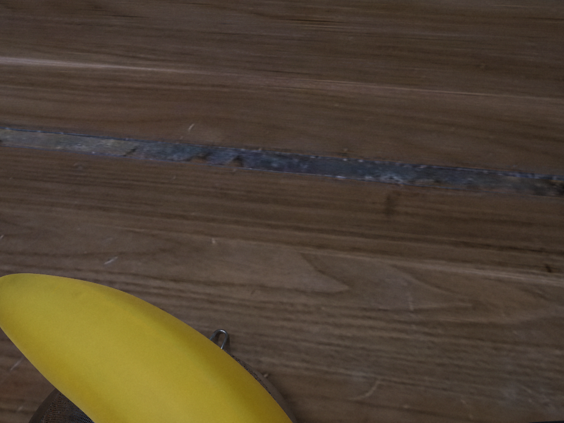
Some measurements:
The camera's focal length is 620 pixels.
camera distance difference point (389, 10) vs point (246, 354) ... 0.226m
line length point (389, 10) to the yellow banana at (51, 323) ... 0.488m
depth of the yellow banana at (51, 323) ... 0.166m
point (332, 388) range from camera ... 0.330m
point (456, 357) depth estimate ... 0.338m
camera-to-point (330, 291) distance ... 0.371m
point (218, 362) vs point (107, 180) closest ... point (218, 362)
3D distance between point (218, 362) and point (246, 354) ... 0.196m
